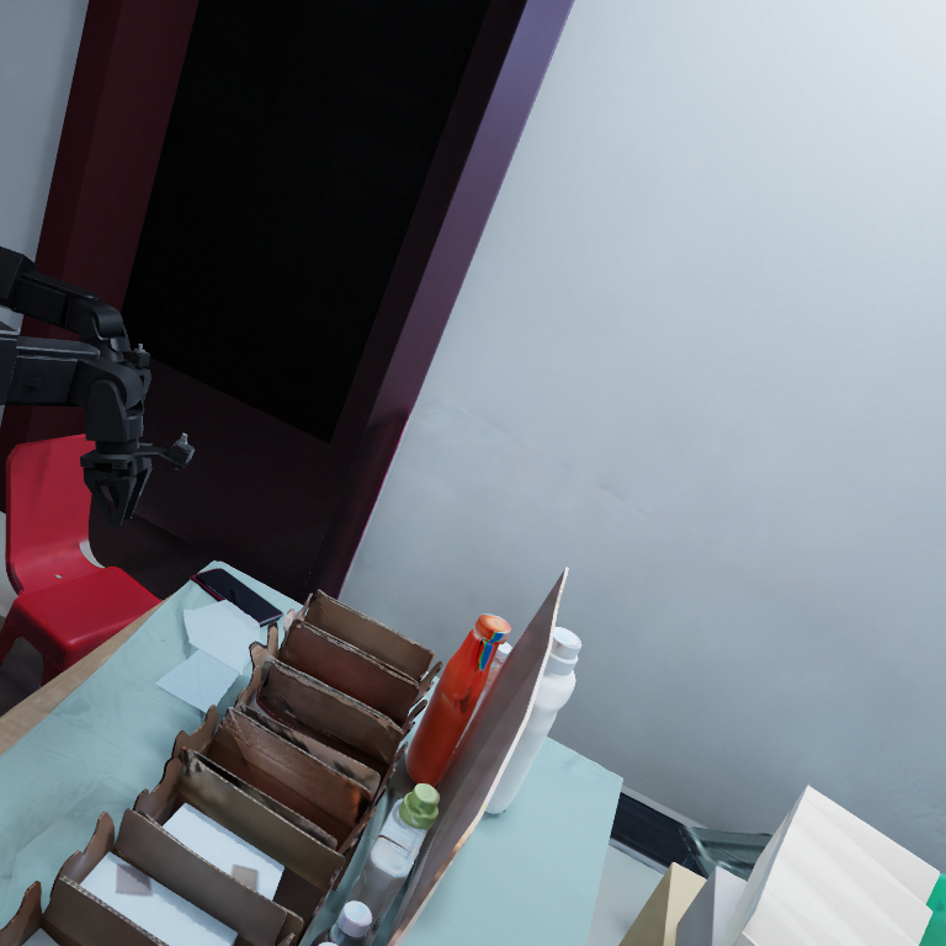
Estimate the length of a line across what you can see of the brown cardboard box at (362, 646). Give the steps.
Real size ≈ 24.4 cm
Endpoints: (286, 614), (433, 677)
Apparent size = √((433 − 286)² + (677 − 614)²) = 160 px
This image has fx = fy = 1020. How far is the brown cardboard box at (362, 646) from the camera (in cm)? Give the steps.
Distance = focal length × real size ÷ apparent size = 1020 × 24.4 ÷ 160 = 155.6 cm
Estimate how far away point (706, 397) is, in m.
2.06
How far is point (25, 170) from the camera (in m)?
2.51
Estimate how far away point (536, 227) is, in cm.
209.1
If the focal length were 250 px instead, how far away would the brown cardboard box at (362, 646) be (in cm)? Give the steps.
Distance = focal length × real size ÷ apparent size = 250 × 24.4 ÷ 160 = 38.1 cm
